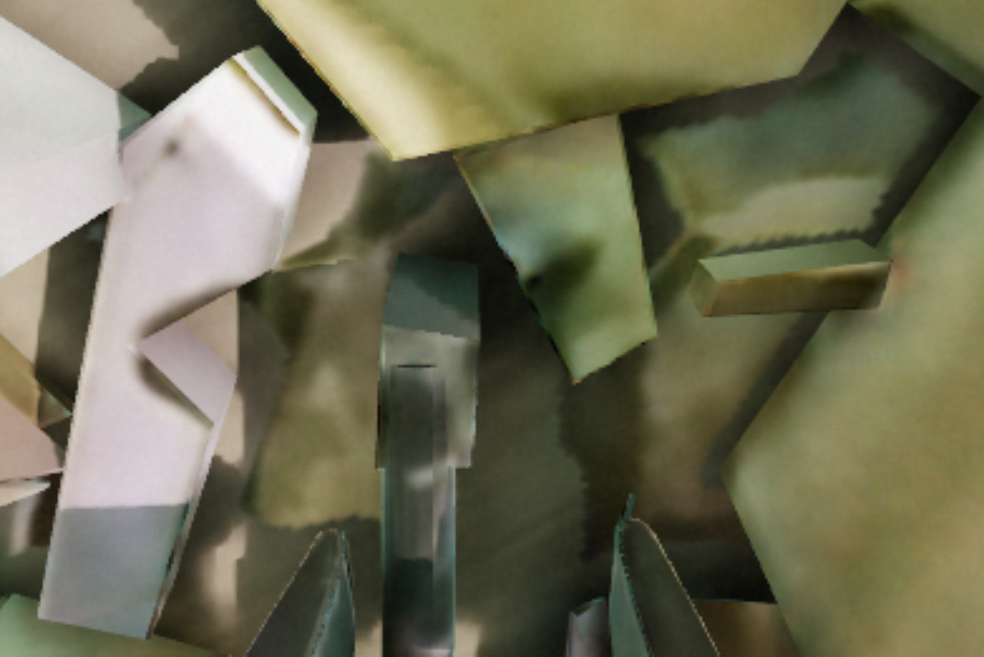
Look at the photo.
- the wood chip at pixel (595, 293) L/R of the fingertips: right
- the pale wooden strip offset from gripper (L/R): left by 4.8cm
- point (934, 79) lateral displacement from the jaws: right by 6.7cm
- point (162, 185) left/right of gripper: left
